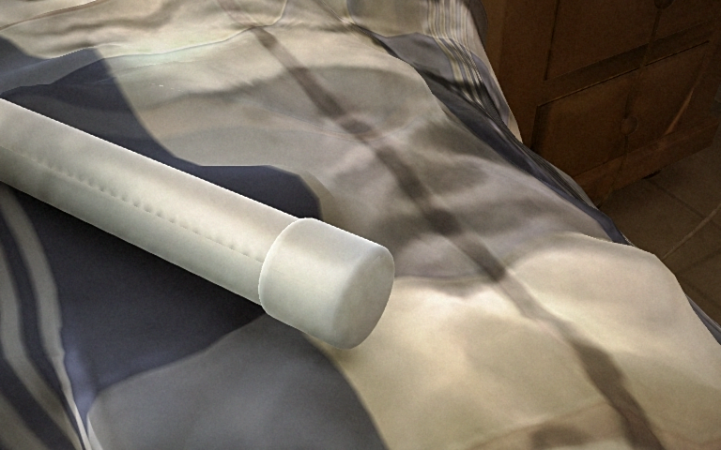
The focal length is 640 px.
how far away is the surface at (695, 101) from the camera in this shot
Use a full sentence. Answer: The estimated depth of the surface at (695, 101) from the camera is 108.5 centimeters.
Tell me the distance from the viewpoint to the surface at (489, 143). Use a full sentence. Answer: In this image, the depth of the surface at (489, 143) is roughly 30.4 centimeters.
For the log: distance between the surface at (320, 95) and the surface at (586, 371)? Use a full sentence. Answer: Going straight from the surface at (320, 95) to the surface at (586, 371) covers 16.3 centimeters.
